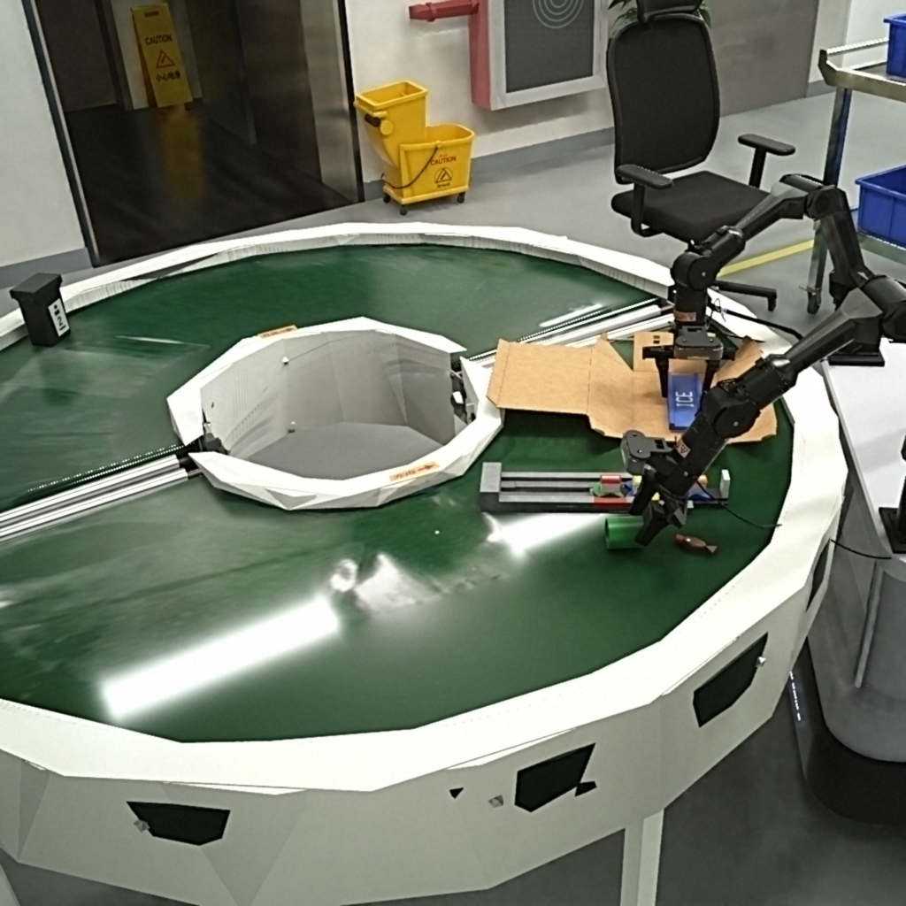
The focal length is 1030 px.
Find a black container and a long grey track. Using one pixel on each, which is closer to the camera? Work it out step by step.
Black container: at (49, 301), depth ≈ 222.3 cm
Long grey track: at (577, 489), depth ≈ 169.2 cm
Compare the depths: 169.2 < 222.3
Closer: long grey track
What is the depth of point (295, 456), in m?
3.336
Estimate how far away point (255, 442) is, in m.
2.209
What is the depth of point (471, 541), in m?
1.599
